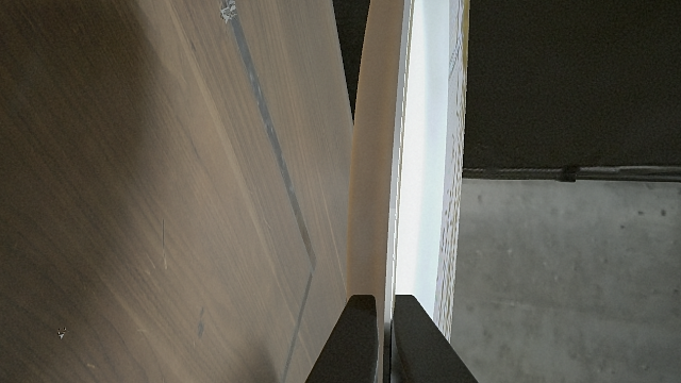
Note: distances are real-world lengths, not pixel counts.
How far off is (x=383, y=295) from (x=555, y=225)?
43.52 inches

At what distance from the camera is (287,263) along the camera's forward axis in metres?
0.804

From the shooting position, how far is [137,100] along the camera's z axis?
450 millimetres

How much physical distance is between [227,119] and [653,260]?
2.636 feet

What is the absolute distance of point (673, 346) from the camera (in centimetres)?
103.1

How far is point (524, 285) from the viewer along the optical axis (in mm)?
1116

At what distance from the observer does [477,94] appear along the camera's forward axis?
102.9 centimetres

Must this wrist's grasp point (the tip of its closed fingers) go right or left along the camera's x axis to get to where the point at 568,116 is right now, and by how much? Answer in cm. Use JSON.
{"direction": "right", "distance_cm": 32.5}

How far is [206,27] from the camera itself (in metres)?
0.540

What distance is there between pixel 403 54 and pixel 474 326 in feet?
3.343

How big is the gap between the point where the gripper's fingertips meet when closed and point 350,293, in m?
0.034

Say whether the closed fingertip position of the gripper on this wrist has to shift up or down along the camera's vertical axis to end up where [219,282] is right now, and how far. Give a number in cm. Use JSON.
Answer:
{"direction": "down", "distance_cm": 5.6}

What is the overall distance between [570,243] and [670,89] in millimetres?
303

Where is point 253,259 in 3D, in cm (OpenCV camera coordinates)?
(-8.4, 6.6, 69.1)

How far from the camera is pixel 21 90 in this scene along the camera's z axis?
343 mm

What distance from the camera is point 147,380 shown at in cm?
49.7

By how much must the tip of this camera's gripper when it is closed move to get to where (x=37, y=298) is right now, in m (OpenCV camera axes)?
(-0.164, 0.034, 0.247)

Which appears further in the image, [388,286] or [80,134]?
[80,134]

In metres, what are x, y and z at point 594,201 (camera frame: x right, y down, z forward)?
(0.426, 0.017, 1.194)

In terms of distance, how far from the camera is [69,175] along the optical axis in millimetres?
387

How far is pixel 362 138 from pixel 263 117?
1.769 ft

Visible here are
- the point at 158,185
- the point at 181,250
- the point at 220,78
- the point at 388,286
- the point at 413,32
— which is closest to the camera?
the point at 388,286

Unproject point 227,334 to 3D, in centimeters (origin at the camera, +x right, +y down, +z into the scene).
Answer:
(-10.2, 12.9, 63.9)

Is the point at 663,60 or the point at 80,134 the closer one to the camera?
the point at 80,134

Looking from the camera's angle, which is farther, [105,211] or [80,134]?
[105,211]

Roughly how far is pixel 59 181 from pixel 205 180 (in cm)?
19.0

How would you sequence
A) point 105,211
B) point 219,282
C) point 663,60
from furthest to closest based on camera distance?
point 663,60, point 219,282, point 105,211
